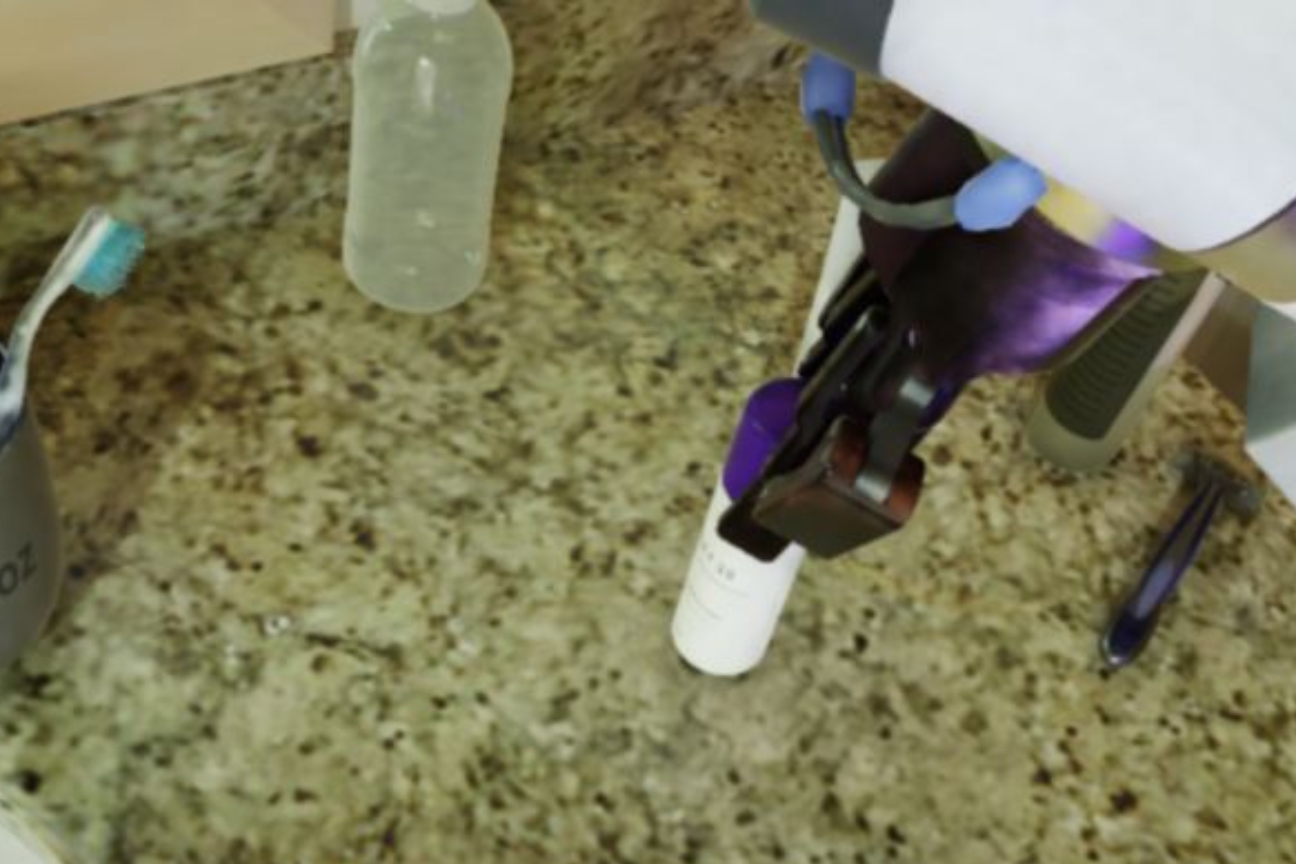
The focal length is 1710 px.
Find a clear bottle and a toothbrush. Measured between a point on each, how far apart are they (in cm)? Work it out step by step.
Clear bottle: at (405, 123), depth ≈ 63.4 cm
Toothbrush: at (101, 254), depth ≈ 47.2 cm
Difference across the image ≈ 9.3 cm
Depth difference = 63.4 − 47.2 = 16.2 cm
Straight-line distance = √(difference across the image² + depth difference²) = √(9.3² + 16.2²) = 18.7 cm
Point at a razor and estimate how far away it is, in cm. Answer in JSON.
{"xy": [1130, 631], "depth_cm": 65.8}
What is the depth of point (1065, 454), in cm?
71.3
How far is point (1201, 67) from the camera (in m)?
0.262
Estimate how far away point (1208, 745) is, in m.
0.643
